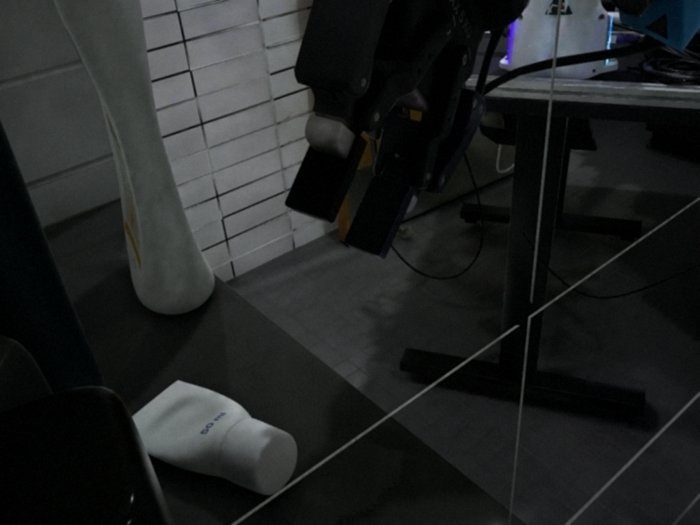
does the large white bottle near [118, 27] exceed 100 millimetres in distance from the camera
Reply YES or NO.
Answer: YES
Estimate how far from the lens the small white tube near [186, 428] is.
Answer: 300 millimetres
Checking: how far is the spot at pixel [267, 155] from my camera right now?
Answer: 1972 millimetres
